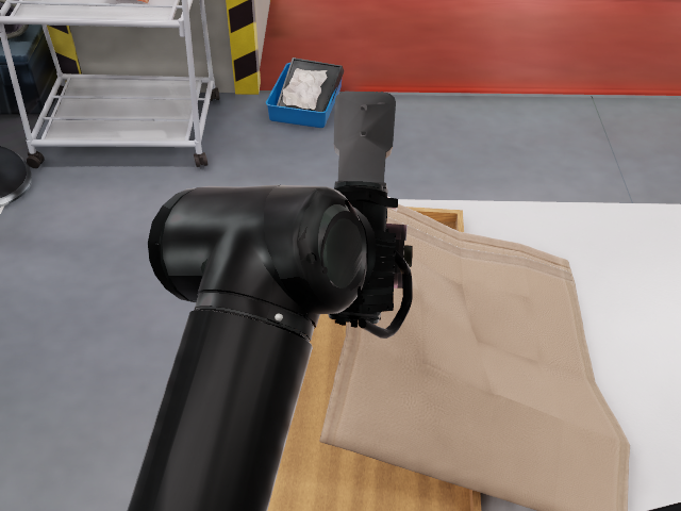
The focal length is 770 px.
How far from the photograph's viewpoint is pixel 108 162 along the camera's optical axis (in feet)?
8.16

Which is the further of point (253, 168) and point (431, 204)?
point (253, 168)

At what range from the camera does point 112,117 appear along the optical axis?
2525mm

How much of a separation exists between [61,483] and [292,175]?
3.859ft

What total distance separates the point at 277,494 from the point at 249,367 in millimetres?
424

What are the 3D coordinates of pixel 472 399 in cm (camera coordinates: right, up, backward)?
(13.3, -14.4, -76.8)

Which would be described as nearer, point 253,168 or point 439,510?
point 439,510

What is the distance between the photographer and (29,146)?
2414mm

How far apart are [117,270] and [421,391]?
1.56 meters

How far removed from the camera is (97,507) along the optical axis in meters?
1.64

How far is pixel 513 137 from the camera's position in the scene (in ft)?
8.57

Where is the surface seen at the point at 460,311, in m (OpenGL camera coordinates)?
(0.140, -0.065, -0.897)

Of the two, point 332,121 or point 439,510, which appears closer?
point 439,510

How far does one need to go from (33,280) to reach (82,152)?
580mm

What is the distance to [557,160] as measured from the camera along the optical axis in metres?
2.53

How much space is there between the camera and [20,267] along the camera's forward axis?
7.032 feet

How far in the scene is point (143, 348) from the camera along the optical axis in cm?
194.5
